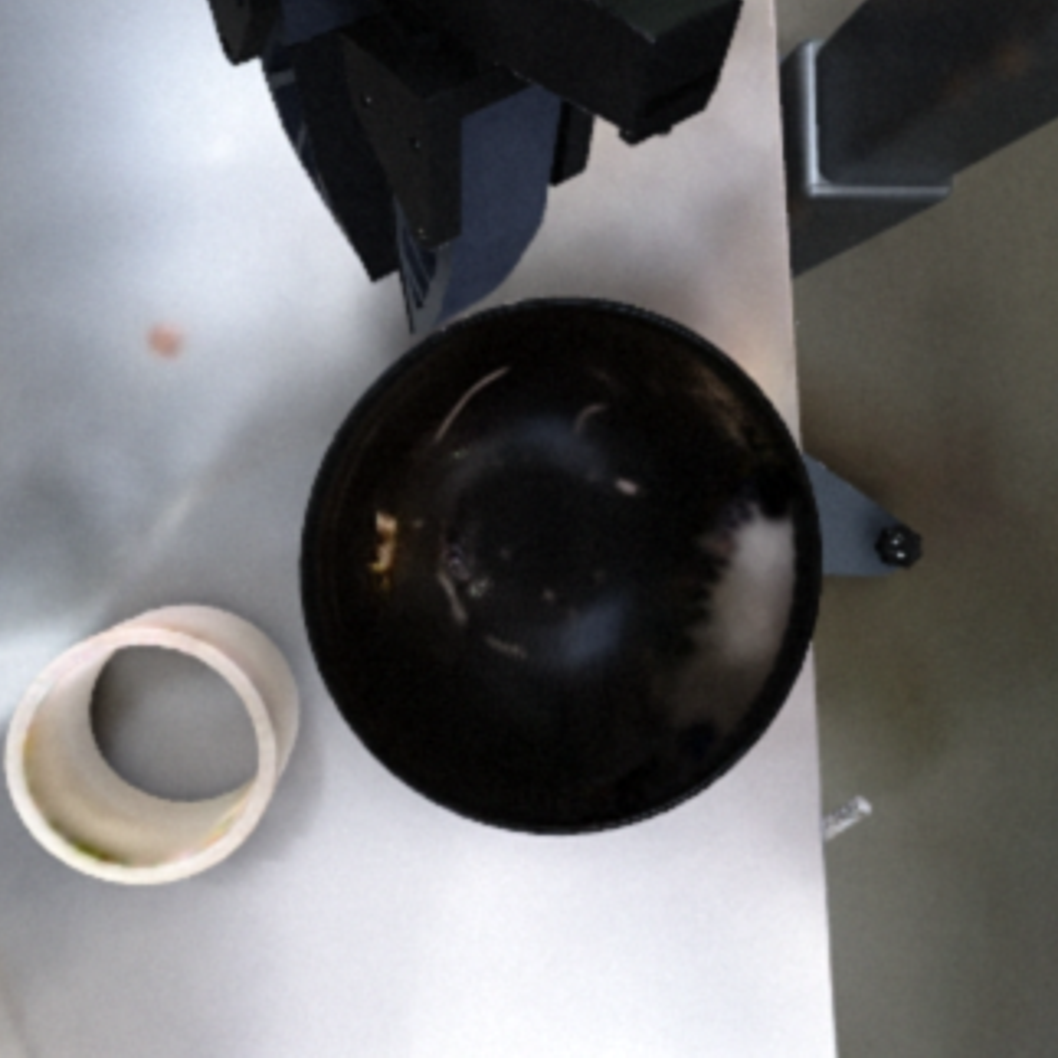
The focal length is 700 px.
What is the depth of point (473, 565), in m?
0.290
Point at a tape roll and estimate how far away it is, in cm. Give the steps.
Location: (63, 764)
Edge pixels: (100, 632), (215, 864)
Span in the image = √((215 - 100)² + (864 - 632)²) = 259 px
Real span ≈ 9.0 cm
Distance from the camera = focal length · real span / span in the image = 700 · 9.0 / 259 = 24.3 cm
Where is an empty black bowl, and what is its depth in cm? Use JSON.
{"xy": [653, 555], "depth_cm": 28.9}
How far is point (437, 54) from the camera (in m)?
0.114
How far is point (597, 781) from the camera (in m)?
0.249
